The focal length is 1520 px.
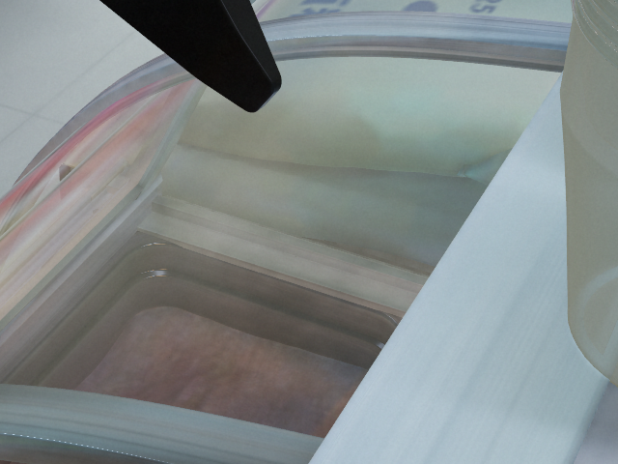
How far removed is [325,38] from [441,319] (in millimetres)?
294

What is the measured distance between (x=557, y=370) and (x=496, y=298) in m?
0.041

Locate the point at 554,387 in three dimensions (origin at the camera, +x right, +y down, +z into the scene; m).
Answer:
(0.076, 0.048, 0.471)

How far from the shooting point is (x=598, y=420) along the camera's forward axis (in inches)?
18.18

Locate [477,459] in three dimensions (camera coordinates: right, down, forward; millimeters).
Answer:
(49, 66, 444)

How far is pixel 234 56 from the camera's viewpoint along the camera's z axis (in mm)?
324

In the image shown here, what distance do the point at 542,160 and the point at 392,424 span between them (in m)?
0.165

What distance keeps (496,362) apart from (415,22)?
30.9cm

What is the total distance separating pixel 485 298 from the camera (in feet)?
1.670

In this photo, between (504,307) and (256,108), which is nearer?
(256,108)

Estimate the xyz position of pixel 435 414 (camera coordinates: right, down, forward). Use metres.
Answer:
(0.038, 0.055, 0.460)

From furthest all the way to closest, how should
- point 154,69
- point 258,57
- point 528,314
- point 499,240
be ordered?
point 154,69 > point 499,240 > point 528,314 > point 258,57

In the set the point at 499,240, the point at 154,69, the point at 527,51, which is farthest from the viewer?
the point at 154,69

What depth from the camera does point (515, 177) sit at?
572 millimetres

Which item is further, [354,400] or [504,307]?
[504,307]

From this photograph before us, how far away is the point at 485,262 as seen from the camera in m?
0.526

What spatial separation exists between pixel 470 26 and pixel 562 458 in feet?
1.120

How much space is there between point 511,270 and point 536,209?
0.040 meters

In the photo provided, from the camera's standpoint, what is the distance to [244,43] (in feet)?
1.052

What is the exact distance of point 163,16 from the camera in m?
0.333

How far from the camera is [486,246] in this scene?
535mm

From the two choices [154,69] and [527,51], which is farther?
[154,69]

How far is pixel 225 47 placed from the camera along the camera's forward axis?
0.324m
